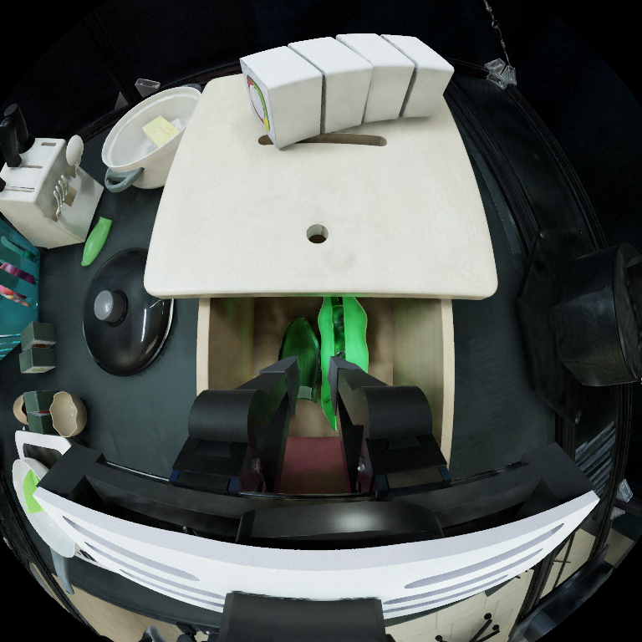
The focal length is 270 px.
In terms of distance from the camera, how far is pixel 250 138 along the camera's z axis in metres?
0.10

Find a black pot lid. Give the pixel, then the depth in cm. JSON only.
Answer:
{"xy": [115, 328], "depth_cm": 18.4}

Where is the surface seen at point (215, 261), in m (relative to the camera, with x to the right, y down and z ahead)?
(-0.040, -0.023, 0.094)

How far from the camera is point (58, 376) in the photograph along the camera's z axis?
7.49 inches

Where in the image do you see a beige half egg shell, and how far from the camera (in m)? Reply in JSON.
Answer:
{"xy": [72, 423], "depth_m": 0.175}

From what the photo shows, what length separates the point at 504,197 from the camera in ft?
0.73

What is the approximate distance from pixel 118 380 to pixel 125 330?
0.05 metres

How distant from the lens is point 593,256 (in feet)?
0.46

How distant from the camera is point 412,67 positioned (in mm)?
71

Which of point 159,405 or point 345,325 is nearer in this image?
point 345,325

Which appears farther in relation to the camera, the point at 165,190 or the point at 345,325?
the point at 345,325

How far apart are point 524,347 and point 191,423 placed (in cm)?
26.9

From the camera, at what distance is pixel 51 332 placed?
0.19 meters

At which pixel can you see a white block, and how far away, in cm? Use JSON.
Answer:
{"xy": [267, 73], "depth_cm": 6.6}

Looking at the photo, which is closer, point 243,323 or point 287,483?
point 287,483

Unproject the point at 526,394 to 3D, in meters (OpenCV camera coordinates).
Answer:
(0.197, 0.070, 0.196)

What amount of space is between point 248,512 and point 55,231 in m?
0.32

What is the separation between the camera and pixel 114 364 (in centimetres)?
18.2

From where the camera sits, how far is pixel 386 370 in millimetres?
182

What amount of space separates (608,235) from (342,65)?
0.48 metres
